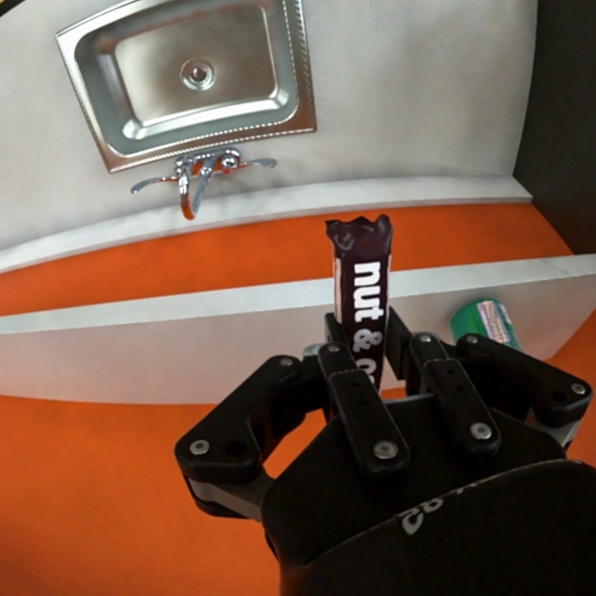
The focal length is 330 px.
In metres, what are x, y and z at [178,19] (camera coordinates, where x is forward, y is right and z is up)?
(0.495, -0.238, 0.591)

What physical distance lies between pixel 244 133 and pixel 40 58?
495 mm

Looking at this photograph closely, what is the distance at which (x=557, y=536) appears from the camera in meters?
0.024

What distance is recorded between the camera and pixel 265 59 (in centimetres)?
59.3

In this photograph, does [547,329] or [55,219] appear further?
[55,219]

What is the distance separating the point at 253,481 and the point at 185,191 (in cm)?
47.0

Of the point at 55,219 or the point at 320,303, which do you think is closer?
the point at 320,303

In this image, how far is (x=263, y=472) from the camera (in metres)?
0.080

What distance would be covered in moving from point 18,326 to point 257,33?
692mm

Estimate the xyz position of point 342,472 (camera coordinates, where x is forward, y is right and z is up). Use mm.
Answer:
(71, 11, -41)

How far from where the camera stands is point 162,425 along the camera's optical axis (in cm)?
40.2

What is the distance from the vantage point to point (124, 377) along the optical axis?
1.160ft

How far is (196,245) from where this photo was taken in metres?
0.652

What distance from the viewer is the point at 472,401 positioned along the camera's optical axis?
8.0cm

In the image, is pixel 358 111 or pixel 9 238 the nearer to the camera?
pixel 358 111

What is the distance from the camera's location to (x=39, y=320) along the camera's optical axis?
278 millimetres

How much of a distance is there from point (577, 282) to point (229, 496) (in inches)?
14.28
